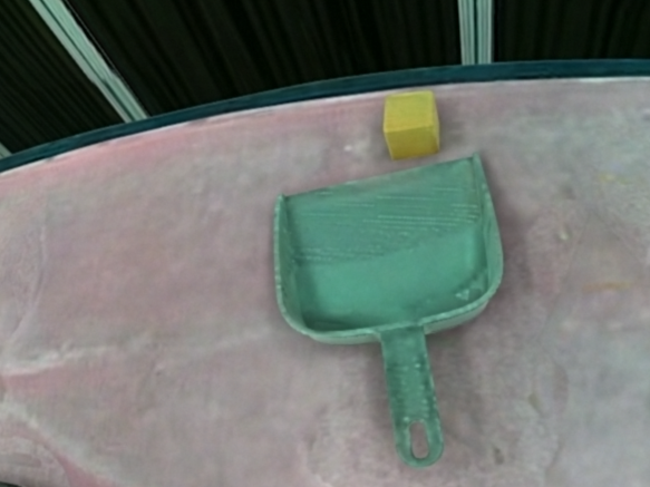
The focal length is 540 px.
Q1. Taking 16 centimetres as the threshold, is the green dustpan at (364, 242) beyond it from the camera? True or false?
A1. True.

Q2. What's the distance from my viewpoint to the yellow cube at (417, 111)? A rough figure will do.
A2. Approx. 37 centimetres.

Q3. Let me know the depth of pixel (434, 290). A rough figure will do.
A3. Approx. 33 centimetres.

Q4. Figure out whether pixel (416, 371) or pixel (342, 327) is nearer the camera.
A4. Pixel (416, 371).

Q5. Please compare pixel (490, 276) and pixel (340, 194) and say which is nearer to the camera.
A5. Pixel (490, 276).

